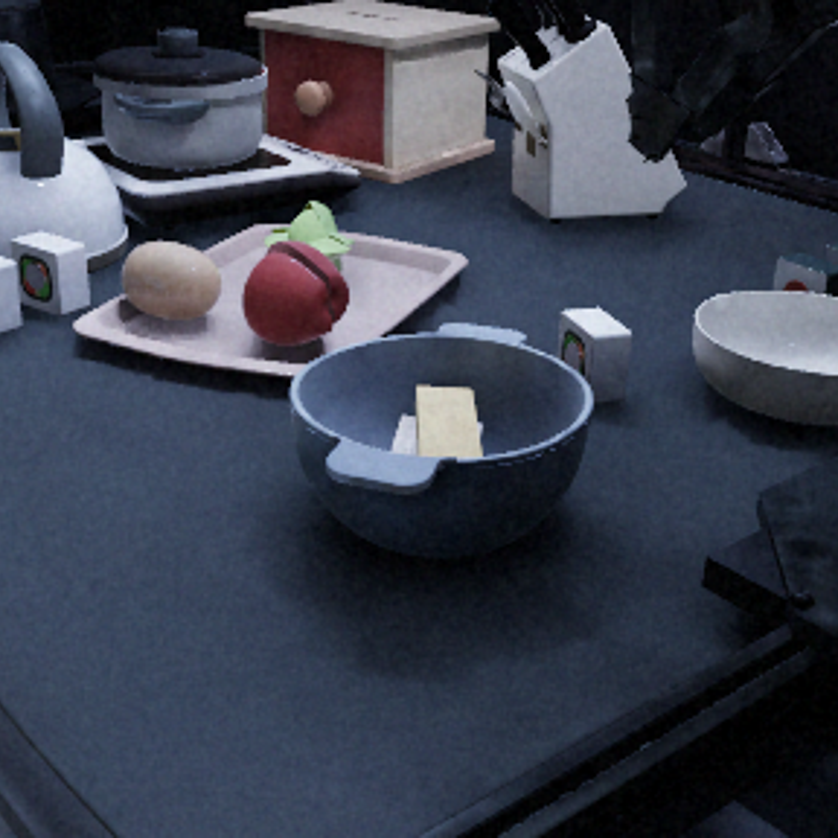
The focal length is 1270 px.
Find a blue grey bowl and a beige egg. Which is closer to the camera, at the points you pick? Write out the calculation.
Blue grey bowl: at (472, 513), depth: about 45.7 cm
Beige egg: at (190, 280), depth: about 66.3 cm
Compare the depths: 45.7 < 66.3
Answer: blue grey bowl
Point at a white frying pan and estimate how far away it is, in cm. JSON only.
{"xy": [789, 344], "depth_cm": 68.5}
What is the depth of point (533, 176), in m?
0.90
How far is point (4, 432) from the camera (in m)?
0.56
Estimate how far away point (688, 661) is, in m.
0.43
